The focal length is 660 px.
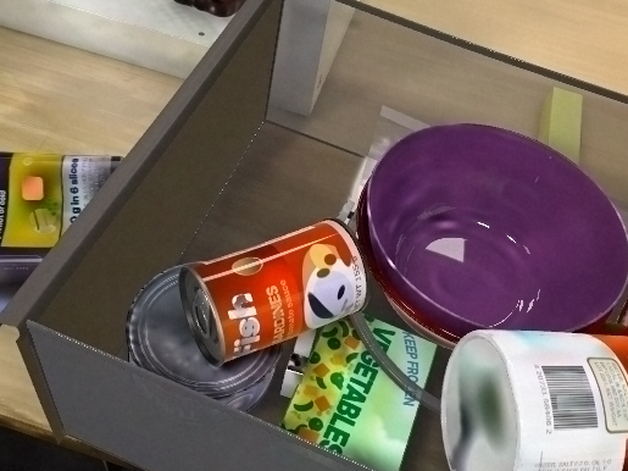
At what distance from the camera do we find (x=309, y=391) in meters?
0.36

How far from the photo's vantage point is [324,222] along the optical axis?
1.176ft

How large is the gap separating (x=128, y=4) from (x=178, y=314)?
287 mm

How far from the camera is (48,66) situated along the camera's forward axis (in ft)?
1.72

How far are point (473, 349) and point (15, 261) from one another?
24.3 cm

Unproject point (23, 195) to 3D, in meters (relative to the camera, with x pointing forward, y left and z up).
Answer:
(0.374, 0.164, 0.022)

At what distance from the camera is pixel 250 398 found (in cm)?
35.4

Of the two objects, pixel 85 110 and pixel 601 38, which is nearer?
pixel 85 110

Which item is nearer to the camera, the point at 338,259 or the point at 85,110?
the point at 338,259

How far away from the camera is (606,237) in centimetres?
41.0

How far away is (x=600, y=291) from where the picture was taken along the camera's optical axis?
0.39m

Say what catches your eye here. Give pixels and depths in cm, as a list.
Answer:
- red can (316, 265): 33.4 cm

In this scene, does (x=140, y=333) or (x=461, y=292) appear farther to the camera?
(x=461, y=292)

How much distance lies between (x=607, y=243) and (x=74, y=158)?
0.33 metres

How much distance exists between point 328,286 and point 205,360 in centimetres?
7.7

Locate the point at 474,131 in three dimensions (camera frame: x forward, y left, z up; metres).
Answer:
(0.440, -0.106, 0.068)

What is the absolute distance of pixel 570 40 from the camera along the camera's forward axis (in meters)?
0.65

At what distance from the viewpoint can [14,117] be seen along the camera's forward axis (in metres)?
0.48
